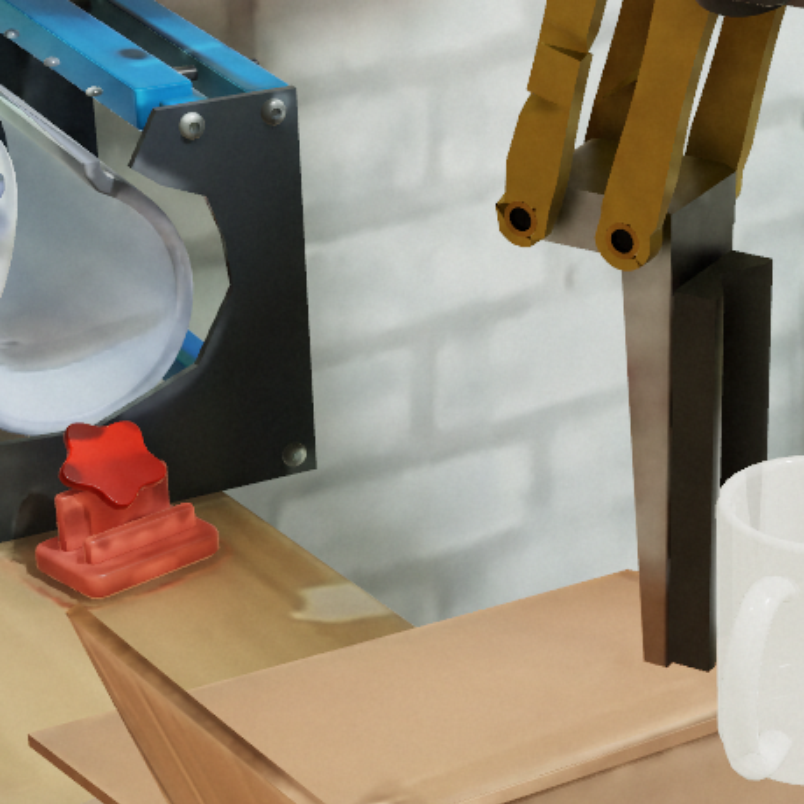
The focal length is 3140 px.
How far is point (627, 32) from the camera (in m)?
0.505
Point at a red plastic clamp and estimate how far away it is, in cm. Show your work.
Pixel: (130, 514)
Edge pixels: (38, 568), (166, 470)
Size in the image = √((166 - 38)² + (568 - 470)²) = 161 px
True size ≈ 4.8 cm
Depth = focal length × true size / size in the image = 3140 × 4.8 / 161 = 93.6 cm
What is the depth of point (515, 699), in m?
0.700
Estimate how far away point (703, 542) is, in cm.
51.1
